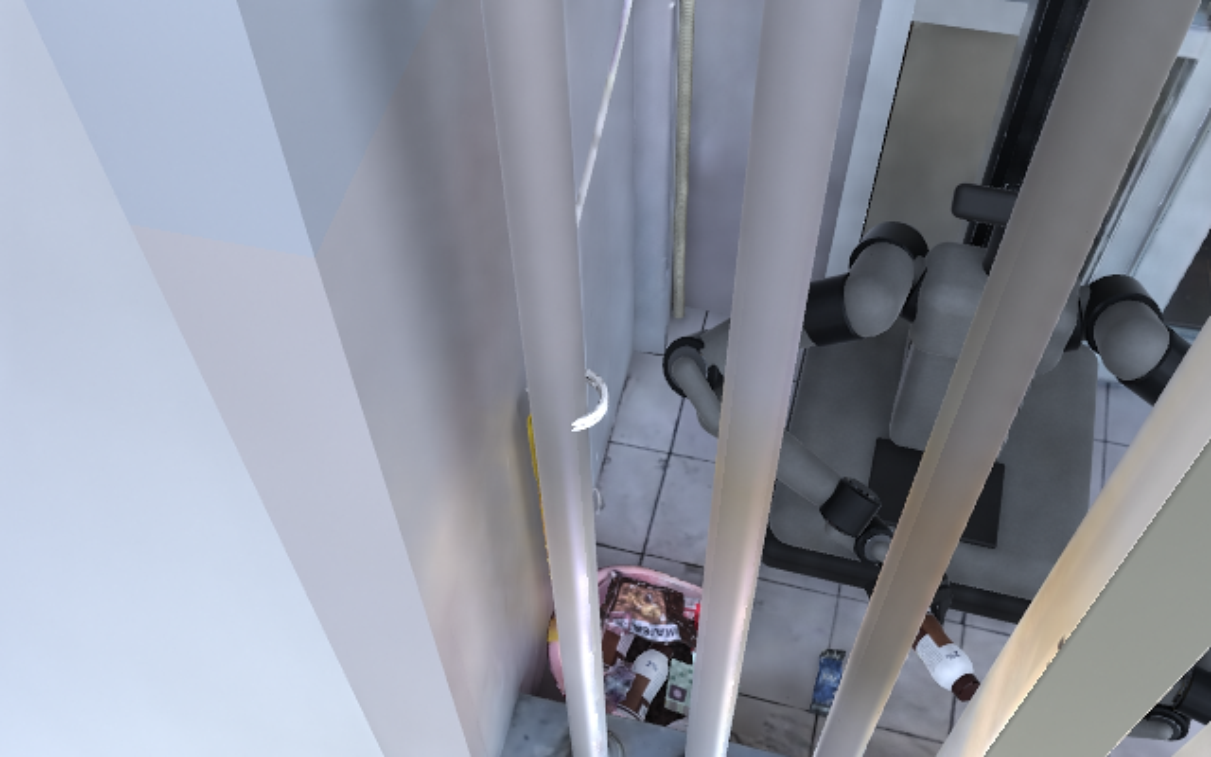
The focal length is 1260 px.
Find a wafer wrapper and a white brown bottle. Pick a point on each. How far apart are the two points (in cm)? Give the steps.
Wafer wrapper: pixel (631, 600), depth ≈ 198.8 cm
White brown bottle: pixel (937, 650), depth ≈ 173.9 cm
Offset across the image ≈ 41.7 cm
Depth offset = 198.8 − 173.9 = 24.9 cm
Straight-line distance = √(offset across the image² + depth offset²) = √(41.7² + 24.9²) = 48.6 cm
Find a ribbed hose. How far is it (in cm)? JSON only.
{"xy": [684, 178], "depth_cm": 207.2}
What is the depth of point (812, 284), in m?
1.63
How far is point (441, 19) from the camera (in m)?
0.95
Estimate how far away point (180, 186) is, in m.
0.77
